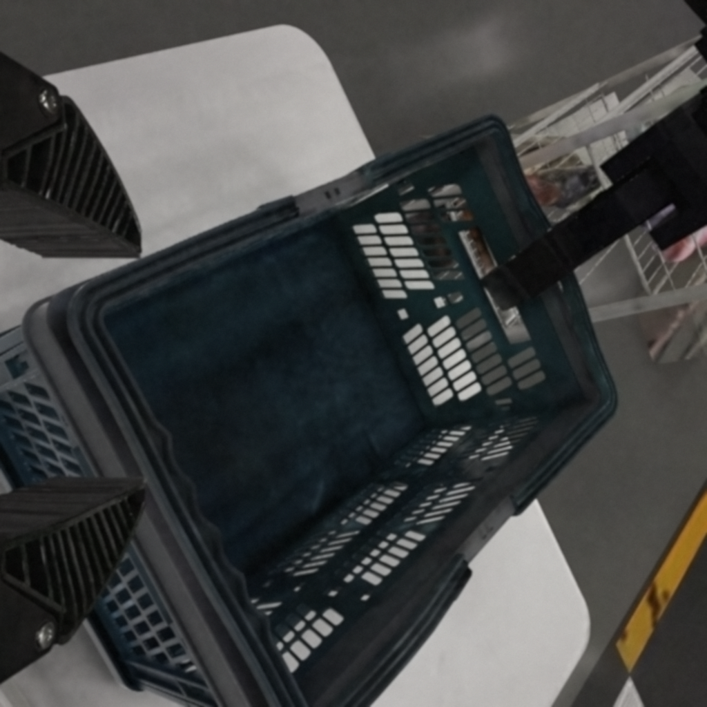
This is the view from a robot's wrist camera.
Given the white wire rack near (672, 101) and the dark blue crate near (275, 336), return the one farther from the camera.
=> the white wire rack
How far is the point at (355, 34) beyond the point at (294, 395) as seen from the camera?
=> 123.2 cm behind.
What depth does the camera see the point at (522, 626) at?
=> I'd say 62.4 cm.
